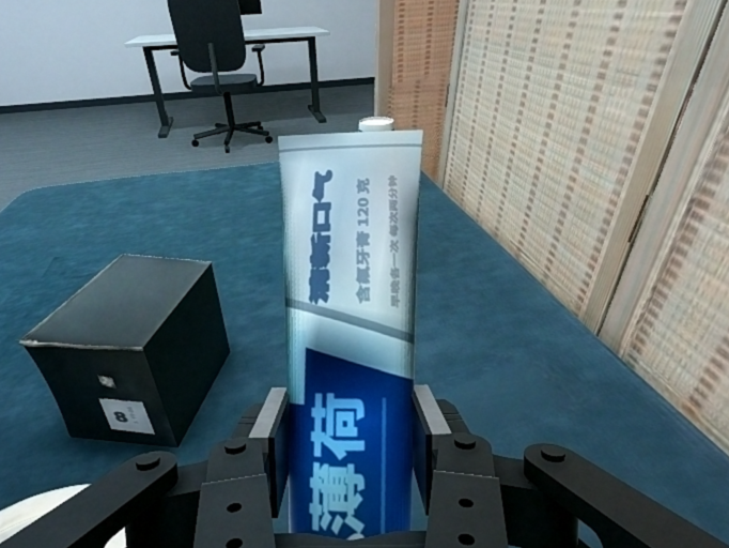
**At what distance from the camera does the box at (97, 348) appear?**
0.280 m

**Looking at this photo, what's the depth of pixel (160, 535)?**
0.097 m

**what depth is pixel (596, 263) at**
0.455 m

